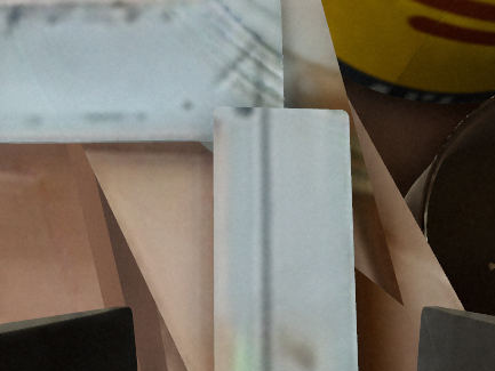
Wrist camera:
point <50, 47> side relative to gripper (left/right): Left
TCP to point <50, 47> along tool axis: 5 cm
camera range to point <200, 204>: 12 cm
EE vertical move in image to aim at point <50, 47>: Up
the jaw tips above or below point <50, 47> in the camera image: Below
